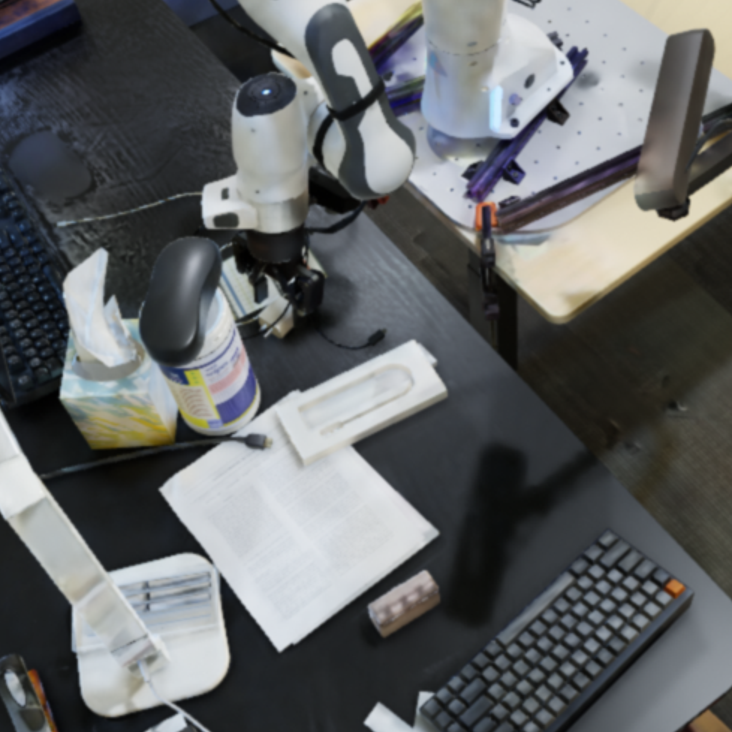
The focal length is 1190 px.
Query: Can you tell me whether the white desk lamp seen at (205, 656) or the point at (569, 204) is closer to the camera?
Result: the white desk lamp seen at (205, 656)
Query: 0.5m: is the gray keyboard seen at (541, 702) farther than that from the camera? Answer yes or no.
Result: yes
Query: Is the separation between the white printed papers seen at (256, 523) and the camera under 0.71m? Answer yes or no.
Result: no
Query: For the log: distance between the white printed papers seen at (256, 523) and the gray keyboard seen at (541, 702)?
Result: 0.41m
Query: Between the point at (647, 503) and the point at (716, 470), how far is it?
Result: 0.15m
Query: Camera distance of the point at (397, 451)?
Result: 1.50m
